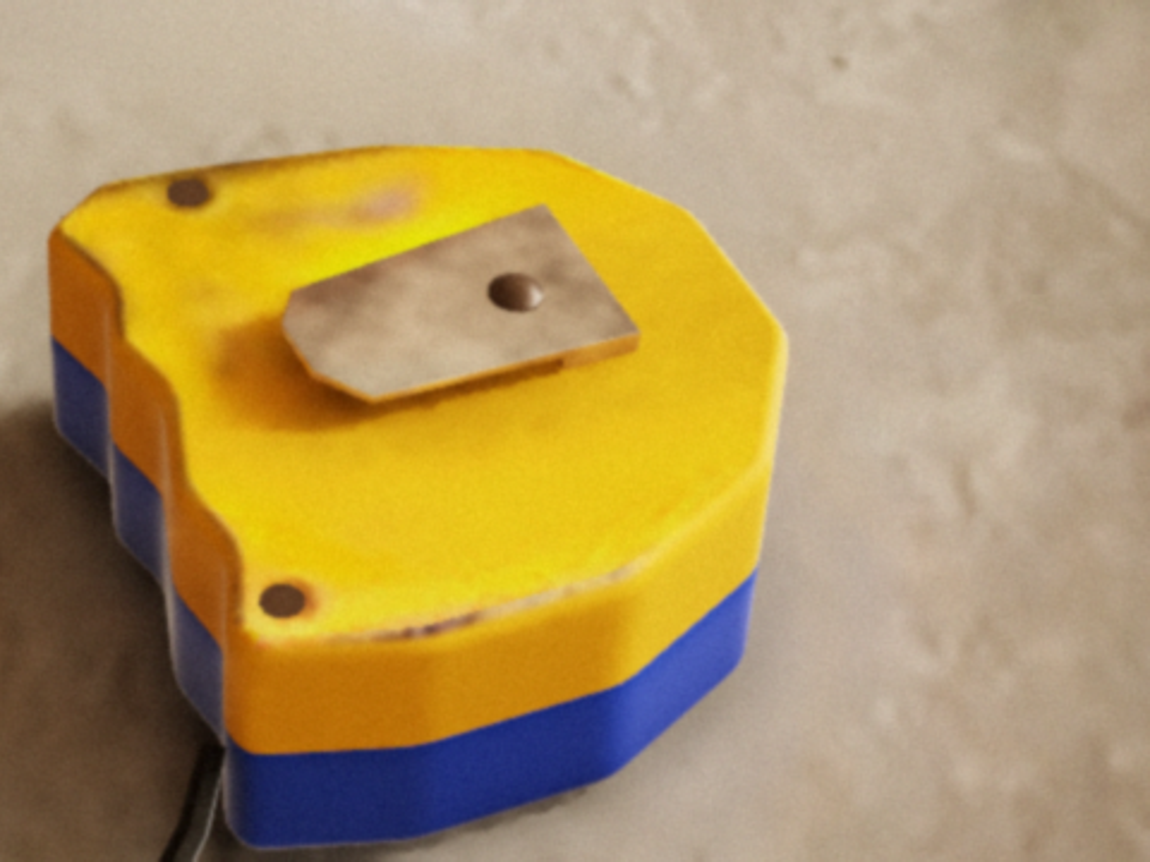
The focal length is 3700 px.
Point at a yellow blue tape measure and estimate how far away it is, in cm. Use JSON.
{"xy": [422, 628], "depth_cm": 35.5}
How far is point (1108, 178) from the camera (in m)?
0.46
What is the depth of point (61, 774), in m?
0.38
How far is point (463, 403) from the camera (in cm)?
37.8
